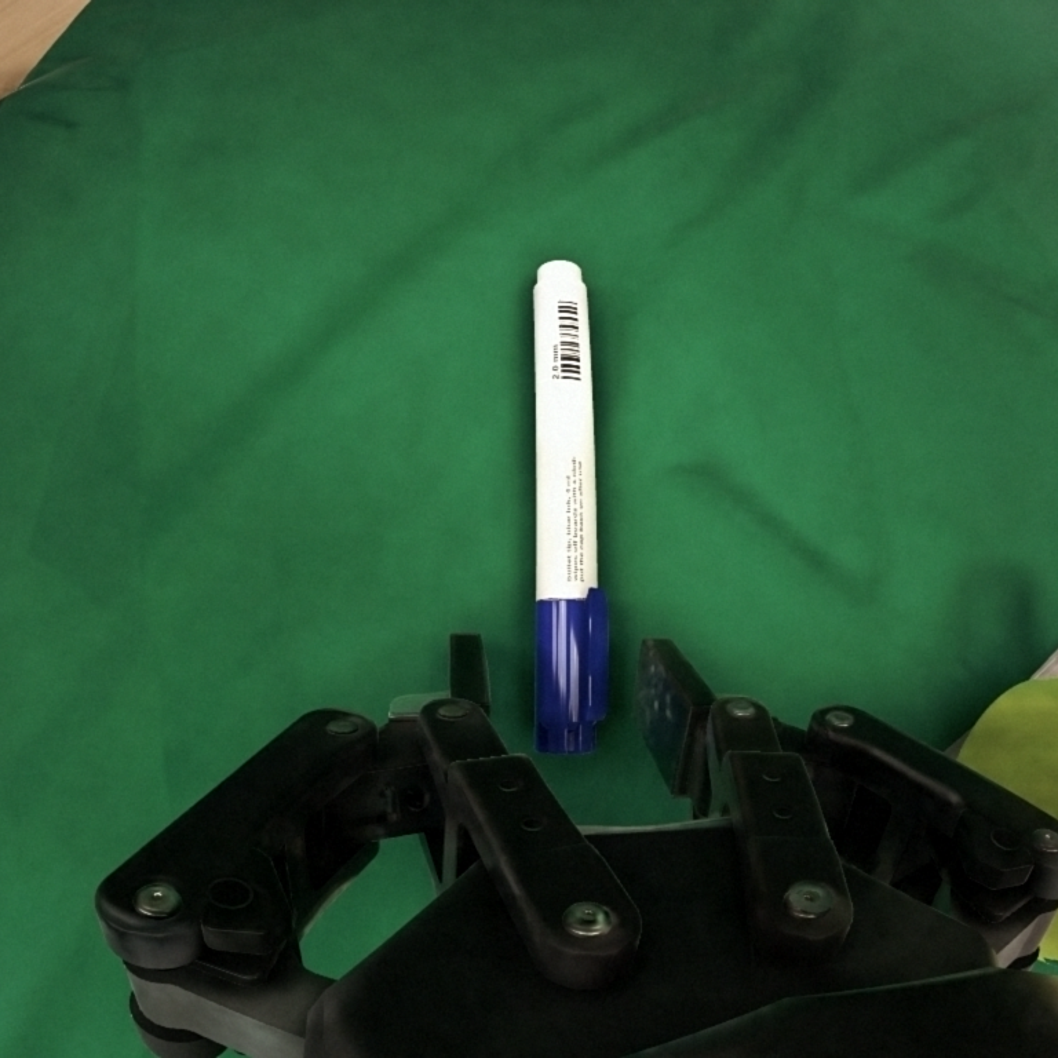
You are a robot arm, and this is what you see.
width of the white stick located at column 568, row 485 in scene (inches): 0.6
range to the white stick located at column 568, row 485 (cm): 17.6
